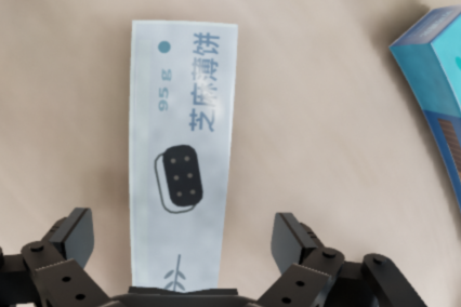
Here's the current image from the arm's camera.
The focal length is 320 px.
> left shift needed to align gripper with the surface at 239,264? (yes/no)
no
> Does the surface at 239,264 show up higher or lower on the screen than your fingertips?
lower
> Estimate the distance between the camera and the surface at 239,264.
approximately 210mm
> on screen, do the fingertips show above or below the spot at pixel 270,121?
below
